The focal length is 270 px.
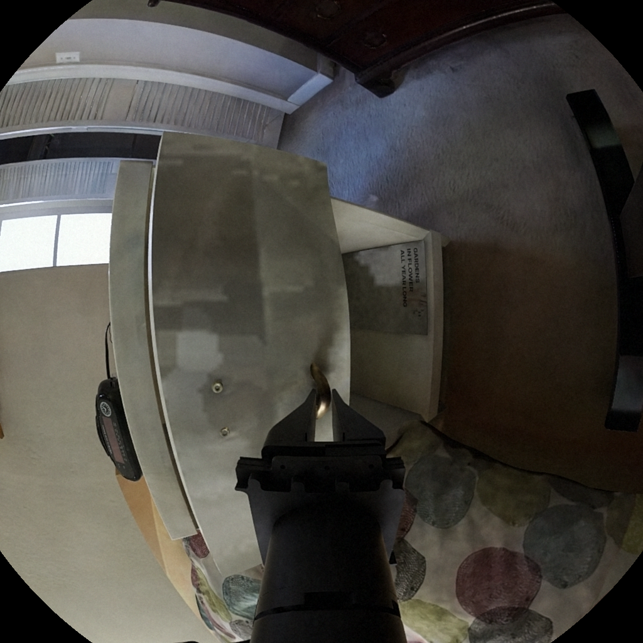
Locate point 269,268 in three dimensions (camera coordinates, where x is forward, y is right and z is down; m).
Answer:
(0.186, -0.037, -0.037)

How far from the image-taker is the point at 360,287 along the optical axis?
71.7 cm

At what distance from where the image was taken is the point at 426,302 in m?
0.56

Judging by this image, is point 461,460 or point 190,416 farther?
point 461,460

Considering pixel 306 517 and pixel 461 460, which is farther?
pixel 461 460

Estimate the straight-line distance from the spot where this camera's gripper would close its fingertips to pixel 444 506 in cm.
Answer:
33.3

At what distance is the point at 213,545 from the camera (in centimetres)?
17.4

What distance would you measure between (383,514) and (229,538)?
0.17 m

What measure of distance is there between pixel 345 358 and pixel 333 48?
837mm

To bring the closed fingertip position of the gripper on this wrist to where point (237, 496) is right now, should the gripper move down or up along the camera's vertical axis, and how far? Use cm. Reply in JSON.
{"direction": "down", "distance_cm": 8.0}

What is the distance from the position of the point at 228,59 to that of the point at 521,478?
1523 mm

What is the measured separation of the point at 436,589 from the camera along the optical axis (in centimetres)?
23.8

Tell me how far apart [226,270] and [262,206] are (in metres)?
0.06

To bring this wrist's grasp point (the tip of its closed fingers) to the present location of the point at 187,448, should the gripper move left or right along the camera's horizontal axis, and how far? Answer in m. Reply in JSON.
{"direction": "left", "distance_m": 0.089}

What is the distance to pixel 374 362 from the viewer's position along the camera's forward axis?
704mm

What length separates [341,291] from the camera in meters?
0.22

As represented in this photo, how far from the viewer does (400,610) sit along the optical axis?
0.26 metres

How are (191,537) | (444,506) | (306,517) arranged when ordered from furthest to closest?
1. (191,537)
2. (444,506)
3. (306,517)

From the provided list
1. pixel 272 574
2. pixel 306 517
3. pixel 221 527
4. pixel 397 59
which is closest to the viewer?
pixel 272 574

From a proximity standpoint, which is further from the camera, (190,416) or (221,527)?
(221,527)

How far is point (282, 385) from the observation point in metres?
0.19

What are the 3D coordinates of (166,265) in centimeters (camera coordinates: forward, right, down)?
(14.2, -9.3, -3.3)

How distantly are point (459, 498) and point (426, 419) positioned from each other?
0.845ft

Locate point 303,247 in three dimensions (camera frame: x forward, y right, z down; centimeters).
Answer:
(20.5, -1.4, -5.8)

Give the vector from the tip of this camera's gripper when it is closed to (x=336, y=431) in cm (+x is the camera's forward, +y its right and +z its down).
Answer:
(-4.3, 0.7, 1.2)

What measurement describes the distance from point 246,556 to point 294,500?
191 mm

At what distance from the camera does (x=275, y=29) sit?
0.40 metres
